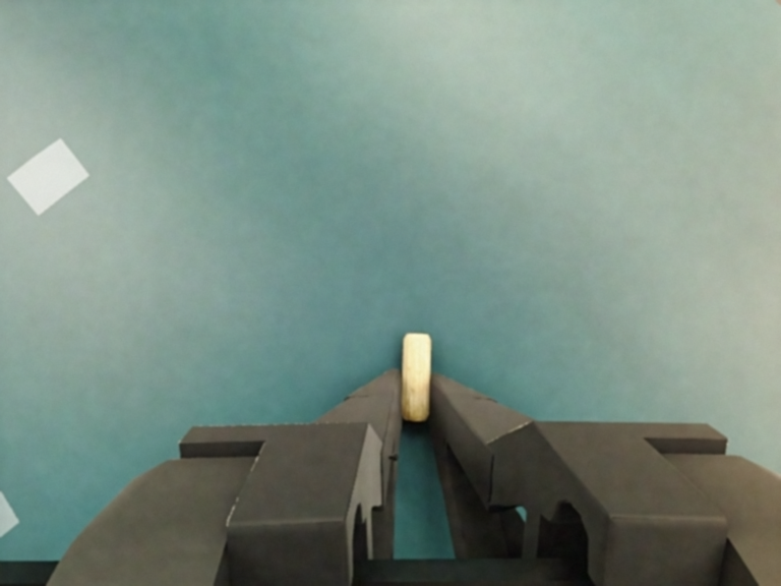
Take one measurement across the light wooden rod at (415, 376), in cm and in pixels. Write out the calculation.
True size ~ 2.5 cm
Opposite edges: (414, 420), (417, 334)
Size in the image = sqrt((417 - 414)**2 + (420 - 334)**2) = 86 px
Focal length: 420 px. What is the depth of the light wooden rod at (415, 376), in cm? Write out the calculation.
Depth = focal length * true size / size in the image = 420 * 2.5 / 86 = 12.2 cm
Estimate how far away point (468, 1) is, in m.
0.15
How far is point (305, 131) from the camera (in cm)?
14.0
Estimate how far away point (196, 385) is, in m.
0.13
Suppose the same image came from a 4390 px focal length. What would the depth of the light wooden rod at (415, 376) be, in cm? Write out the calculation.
Depth = focal length * true size / size in the image = 4390 * 2.5 / 86 = 127.6 cm
